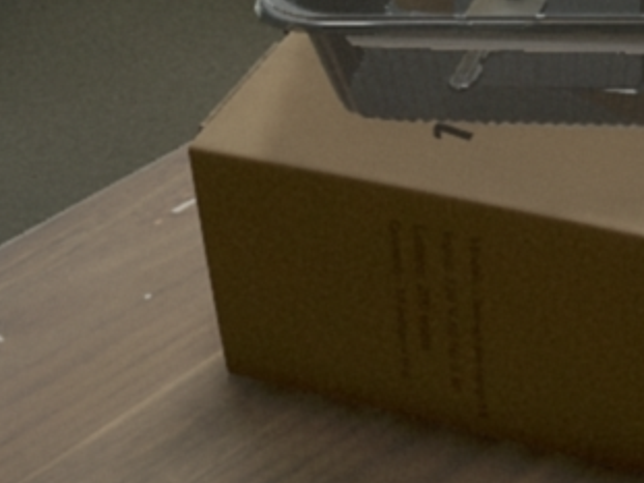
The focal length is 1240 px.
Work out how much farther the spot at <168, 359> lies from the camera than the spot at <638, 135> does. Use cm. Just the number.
8.5
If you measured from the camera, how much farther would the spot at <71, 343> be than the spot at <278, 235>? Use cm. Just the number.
7.0
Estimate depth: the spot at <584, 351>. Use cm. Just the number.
32.6
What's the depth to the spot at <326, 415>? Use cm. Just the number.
38.0
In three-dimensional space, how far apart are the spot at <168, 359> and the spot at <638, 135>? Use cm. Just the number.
17.1
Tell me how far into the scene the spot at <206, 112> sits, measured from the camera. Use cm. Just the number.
214.4
